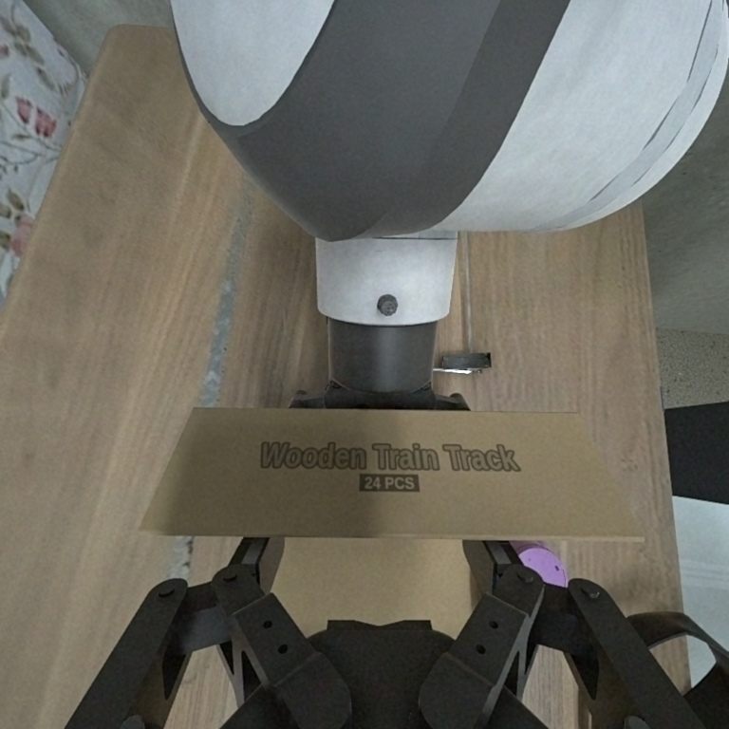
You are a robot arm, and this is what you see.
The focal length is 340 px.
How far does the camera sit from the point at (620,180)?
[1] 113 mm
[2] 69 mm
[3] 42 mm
1
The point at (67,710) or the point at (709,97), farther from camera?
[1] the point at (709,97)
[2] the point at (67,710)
2
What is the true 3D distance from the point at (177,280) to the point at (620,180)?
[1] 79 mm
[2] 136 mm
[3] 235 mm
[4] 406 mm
4
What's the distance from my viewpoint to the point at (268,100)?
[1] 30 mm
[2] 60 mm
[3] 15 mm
2
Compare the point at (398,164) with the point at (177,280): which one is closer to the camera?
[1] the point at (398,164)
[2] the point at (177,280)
1
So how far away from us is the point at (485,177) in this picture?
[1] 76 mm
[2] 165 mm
1
